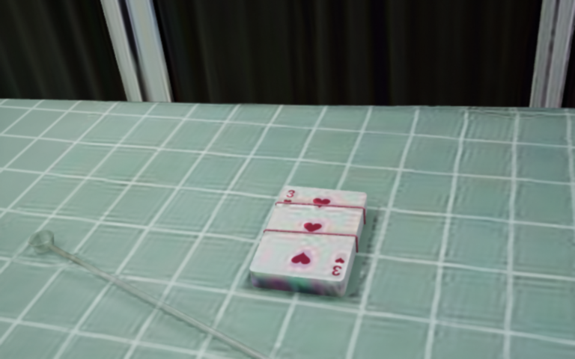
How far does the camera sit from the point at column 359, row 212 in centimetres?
42.0 cm
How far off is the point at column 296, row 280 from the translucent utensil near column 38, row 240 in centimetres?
18.6 cm
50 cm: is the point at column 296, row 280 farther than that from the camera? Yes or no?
no
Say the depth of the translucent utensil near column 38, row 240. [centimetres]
44.2 cm
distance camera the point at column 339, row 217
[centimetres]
41.7 cm
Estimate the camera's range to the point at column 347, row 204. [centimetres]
42.8 cm
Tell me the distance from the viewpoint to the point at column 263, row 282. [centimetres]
38.6 cm
